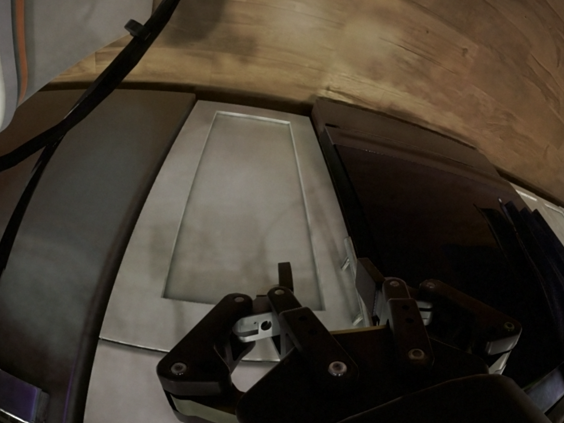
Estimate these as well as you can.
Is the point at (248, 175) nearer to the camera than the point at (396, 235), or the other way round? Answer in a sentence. Between the point at (396, 235) and the point at (248, 175), the lens is nearest to the point at (396, 235).
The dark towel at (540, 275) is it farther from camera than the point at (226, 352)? Yes
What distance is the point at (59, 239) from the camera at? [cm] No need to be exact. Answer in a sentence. The point at (59, 239) is at a depth of 24 cm.
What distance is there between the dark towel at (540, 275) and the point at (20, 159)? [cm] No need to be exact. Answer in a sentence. The point at (20, 159) lies at a distance from the dark towel at (540, 275) of about 55 cm.
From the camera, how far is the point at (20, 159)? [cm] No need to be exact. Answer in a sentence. The z-distance from the camera to the point at (20, 159) is 6 cm.
